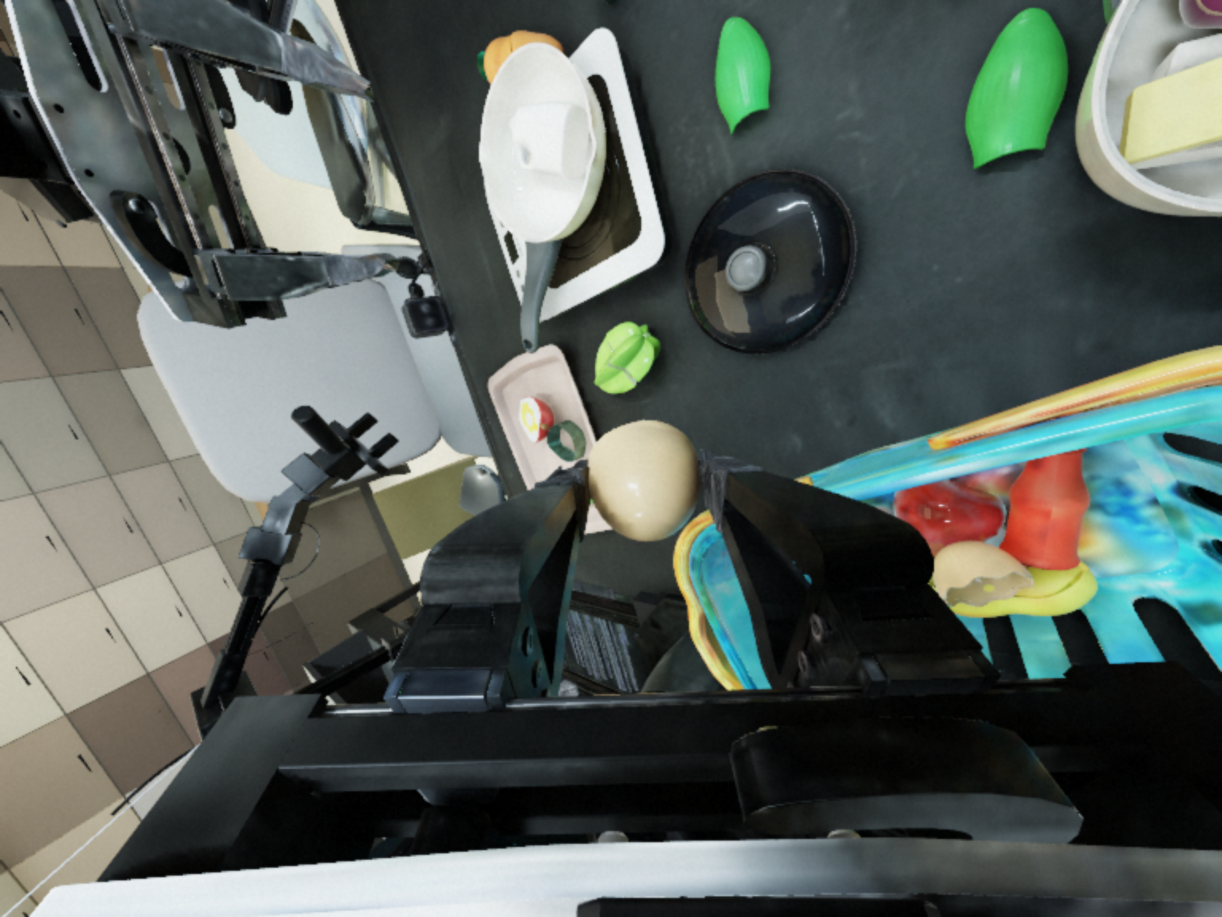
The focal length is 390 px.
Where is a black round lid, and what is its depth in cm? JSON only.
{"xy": [804, 253], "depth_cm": 24.9}
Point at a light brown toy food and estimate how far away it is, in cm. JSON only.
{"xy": [637, 503], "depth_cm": 12.2}
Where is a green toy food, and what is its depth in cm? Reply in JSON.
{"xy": [627, 336], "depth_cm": 32.8}
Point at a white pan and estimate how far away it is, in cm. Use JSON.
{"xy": [509, 193], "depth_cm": 33.4}
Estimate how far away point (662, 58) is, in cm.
27.3
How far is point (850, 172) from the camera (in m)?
0.23
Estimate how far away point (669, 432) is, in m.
0.14
